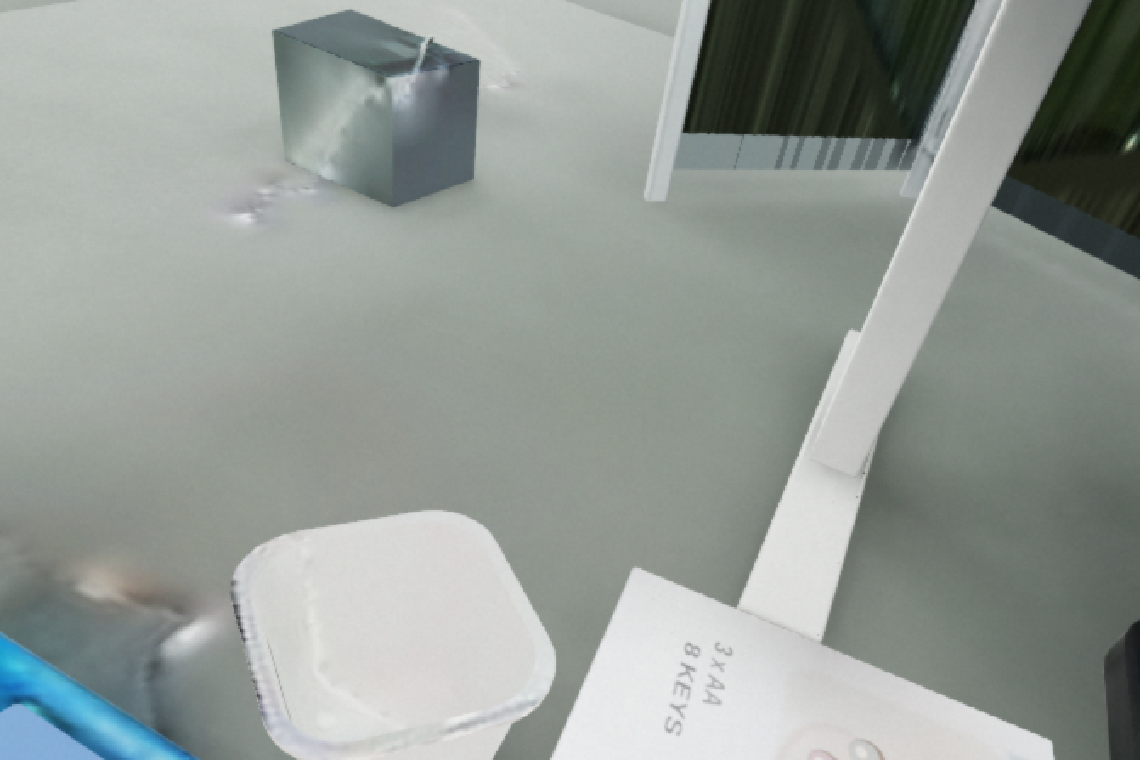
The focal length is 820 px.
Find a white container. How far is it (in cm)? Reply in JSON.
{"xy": [372, 635], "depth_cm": 54.6}
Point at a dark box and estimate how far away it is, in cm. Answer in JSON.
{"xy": [333, 130], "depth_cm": 101.8}
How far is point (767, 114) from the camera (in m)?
1.24
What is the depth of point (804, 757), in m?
0.39
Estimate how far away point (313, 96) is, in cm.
100.2
